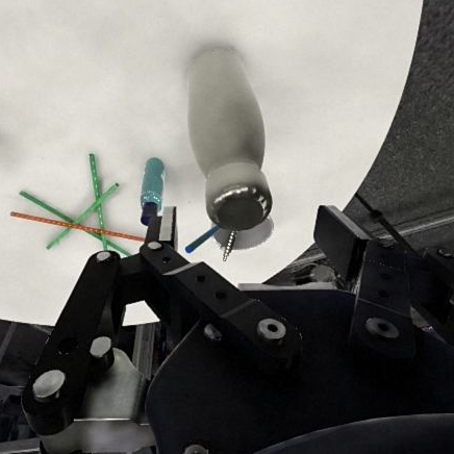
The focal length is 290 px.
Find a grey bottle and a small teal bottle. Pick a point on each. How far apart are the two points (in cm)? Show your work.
Grey bottle: pixel (222, 137), depth ≈ 21.8 cm
Small teal bottle: pixel (155, 192), depth ≈ 40.6 cm
Gap across the image ≈ 7.5 cm
Depth gap = 40.6 - 21.8 = 18.8 cm
Distance = sqrt(gap across the image^2 + depth gap^2) = sqrt(7.5^2 + 18.8^2) = 20.2 cm
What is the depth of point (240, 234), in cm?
48.5
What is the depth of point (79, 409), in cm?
6.6
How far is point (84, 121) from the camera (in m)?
0.422
